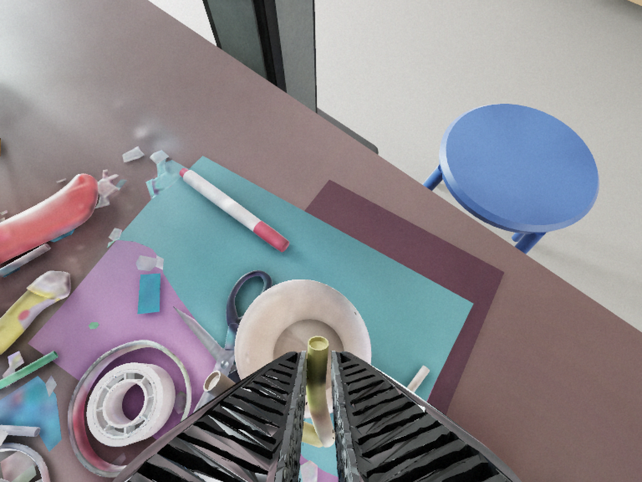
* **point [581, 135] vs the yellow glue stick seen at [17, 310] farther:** point [581, 135]
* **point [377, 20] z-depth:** 61.2 inches
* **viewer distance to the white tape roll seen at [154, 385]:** 9.0 inches
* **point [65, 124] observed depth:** 13.8 inches
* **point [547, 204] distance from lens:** 25.2 inches
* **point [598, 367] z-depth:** 9.9 inches
